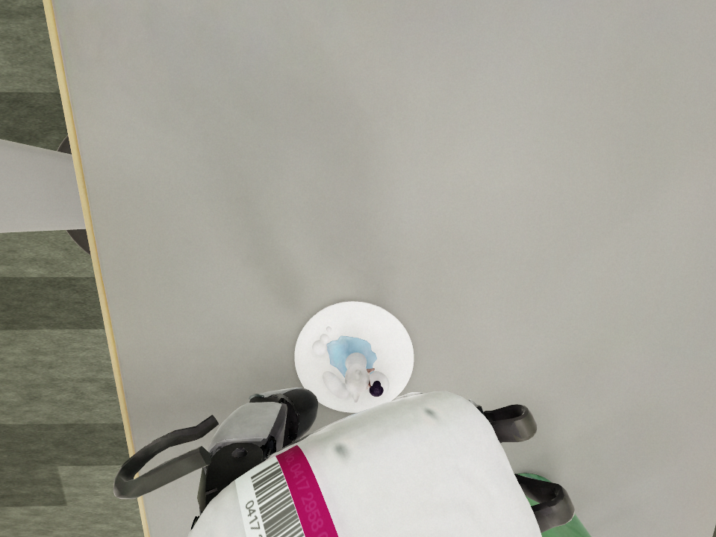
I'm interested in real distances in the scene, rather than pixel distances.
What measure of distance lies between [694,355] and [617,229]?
0.487 ft

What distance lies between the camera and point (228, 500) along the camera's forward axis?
0.200 ft

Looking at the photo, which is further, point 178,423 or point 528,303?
point 178,423

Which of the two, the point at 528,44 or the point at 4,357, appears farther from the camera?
the point at 4,357

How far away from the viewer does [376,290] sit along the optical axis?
23.3 centimetres

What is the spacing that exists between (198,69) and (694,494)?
1.995 feet

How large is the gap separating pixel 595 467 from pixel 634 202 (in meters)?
0.261

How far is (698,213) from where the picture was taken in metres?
0.220

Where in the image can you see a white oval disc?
(330, 345)

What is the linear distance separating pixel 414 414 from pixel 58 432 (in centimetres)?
179.5

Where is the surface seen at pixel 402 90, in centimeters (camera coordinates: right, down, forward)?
(3.4, -13.4, 20.4)

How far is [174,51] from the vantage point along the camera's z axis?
20.0 centimetres

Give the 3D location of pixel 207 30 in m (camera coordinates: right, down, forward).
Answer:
(-0.108, -0.172, 0.197)

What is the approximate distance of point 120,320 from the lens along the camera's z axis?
239 millimetres

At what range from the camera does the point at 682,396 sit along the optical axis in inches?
9.93

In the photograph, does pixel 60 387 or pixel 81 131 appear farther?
pixel 60 387

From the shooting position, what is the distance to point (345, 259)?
22.8 cm

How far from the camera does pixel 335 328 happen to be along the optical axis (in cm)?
23.5
